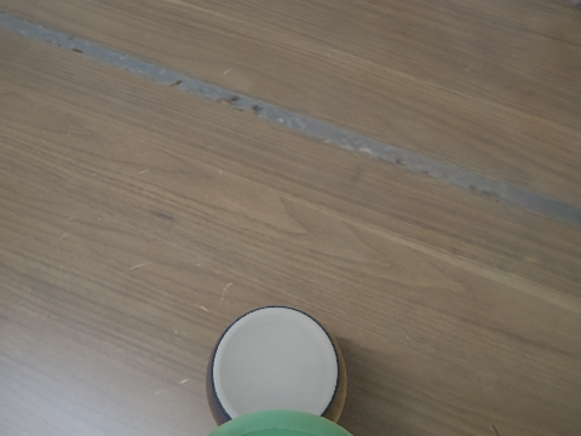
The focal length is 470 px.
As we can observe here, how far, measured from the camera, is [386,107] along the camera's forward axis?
449mm

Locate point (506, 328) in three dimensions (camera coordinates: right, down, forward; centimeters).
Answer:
(16.1, 8.3, 35.3)

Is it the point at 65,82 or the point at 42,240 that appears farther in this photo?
the point at 65,82

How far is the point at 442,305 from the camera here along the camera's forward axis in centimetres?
36.0

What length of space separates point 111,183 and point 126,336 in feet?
0.442

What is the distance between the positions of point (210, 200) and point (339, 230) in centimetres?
11.2

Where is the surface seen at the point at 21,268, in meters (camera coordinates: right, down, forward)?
(-0.211, 0.039, 0.370)

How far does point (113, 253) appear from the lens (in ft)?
1.236

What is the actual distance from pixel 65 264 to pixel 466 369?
0.313 metres

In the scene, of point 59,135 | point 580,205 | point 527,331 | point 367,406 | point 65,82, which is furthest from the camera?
point 65,82

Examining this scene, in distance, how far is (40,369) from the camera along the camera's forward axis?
13.20 inches

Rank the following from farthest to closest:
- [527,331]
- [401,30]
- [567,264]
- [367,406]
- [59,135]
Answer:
[401,30] → [59,135] → [567,264] → [527,331] → [367,406]

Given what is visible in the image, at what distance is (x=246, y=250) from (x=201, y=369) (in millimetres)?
97

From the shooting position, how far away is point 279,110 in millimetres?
445

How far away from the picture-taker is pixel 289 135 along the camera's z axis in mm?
432

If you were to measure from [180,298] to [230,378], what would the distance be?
0.137m

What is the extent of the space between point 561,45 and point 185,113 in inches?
15.29

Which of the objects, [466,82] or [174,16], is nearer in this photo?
[466,82]

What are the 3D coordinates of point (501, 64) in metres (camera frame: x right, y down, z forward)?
(0.212, -0.154, 0.476)

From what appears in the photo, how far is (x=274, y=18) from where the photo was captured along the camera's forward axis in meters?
0.502

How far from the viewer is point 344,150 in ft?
1.395

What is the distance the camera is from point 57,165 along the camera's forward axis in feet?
1.359

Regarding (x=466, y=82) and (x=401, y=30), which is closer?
(x=466, y=82)
